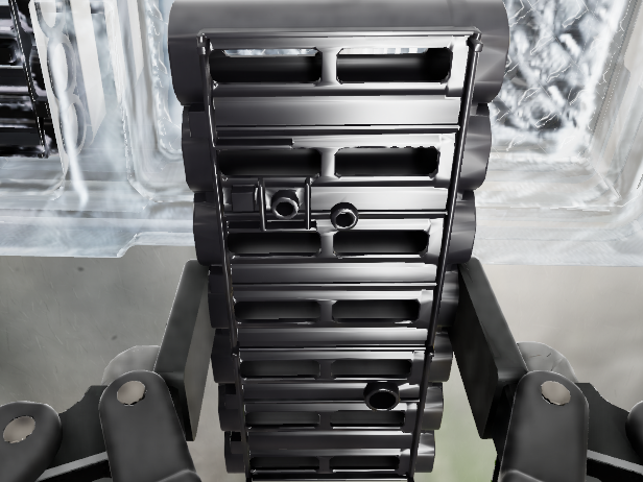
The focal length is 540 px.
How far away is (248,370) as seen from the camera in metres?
0.164

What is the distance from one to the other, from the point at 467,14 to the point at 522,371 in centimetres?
7.1

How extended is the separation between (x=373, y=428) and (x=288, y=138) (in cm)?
9.8

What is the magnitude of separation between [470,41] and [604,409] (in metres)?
0.074

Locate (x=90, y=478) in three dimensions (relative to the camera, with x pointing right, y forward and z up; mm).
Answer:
(-41, 102, -41)

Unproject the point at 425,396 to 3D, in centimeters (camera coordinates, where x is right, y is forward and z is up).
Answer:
(2.8, 15.7, -4.1)

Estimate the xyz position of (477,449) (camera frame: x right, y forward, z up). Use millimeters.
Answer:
(131, 498, -170)

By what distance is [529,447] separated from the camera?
9.7 centimetres

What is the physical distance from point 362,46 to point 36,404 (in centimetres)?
8.9

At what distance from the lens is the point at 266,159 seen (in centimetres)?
12.9

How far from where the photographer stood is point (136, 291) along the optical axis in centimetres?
37.6

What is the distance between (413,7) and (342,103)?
0.074 feet

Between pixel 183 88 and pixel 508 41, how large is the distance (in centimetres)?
6.3

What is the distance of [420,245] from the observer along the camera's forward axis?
0.463 ft

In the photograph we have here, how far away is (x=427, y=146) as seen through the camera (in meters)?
0.111

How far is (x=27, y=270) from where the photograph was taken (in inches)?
14.22

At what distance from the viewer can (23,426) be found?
97 millimetres

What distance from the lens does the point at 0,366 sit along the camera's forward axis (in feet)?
1.366

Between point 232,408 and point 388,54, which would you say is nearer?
point 388,54
